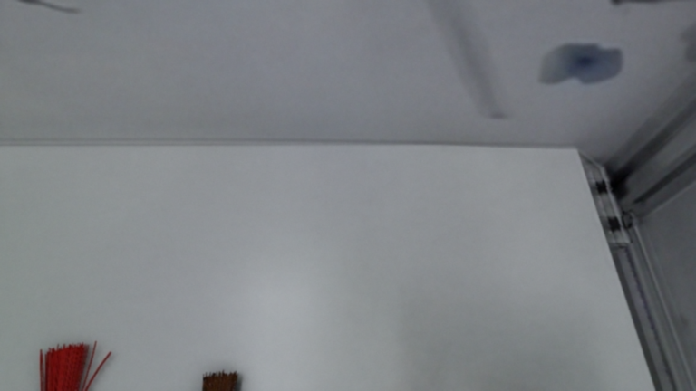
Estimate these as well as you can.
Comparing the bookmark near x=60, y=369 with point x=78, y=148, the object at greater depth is point x=78, y=148.
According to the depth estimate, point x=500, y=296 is 0.257 meters from the camera.
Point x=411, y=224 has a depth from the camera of 0.279 meters.
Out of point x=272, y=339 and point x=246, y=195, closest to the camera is point x=272, y=339.
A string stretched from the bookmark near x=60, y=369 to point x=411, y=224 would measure 0.219 meters.
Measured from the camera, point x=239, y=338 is 0.244 meters away.
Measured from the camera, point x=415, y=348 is 0.242 meters away.
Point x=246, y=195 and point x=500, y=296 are 0.176 meters apart.
